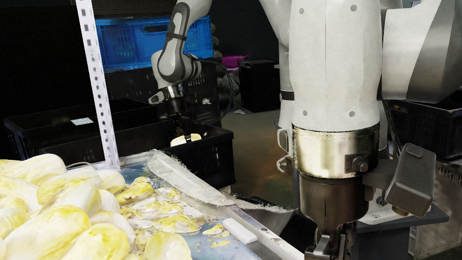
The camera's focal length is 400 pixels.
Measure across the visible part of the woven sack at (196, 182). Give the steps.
Real size ≈ 45.5 cm
Opposite edges: (147, 161), (288, 222)
Size in pixels = sqrt((288 - 147)^2 + (222 - 161)^2) = 154 px
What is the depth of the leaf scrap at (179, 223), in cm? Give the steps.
Real size ≈ 9.3 cm
Opposite edges: (153, 223), (195, 223)
Size in pixels = 195 - 153 = 42 px
Distance = focal length * real size / size in pixels = 400 * 9.3 / 42 = 88.6 cm
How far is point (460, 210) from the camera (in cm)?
212.9
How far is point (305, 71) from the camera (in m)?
0.354
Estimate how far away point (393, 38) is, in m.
0.400
